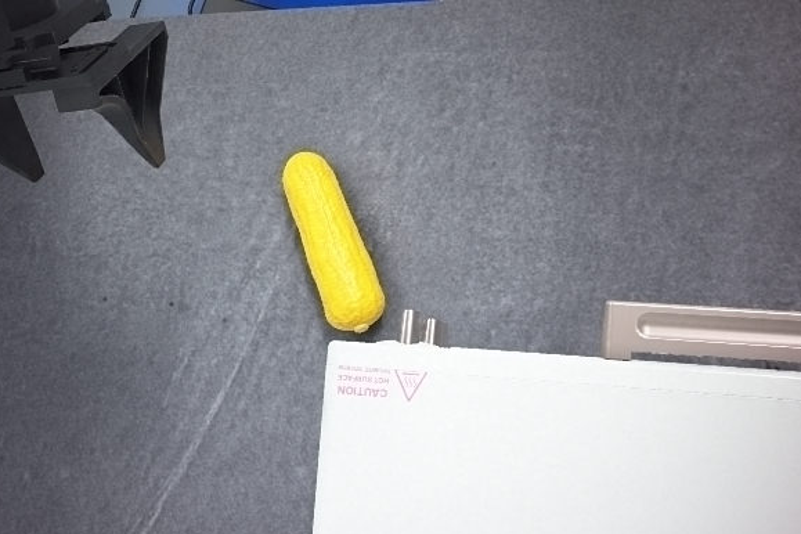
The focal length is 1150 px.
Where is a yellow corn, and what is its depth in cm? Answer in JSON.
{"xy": [361, 303], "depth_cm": 76.9}
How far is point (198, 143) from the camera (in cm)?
85.0
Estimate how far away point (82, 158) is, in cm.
87.2
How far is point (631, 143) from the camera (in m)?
0.77
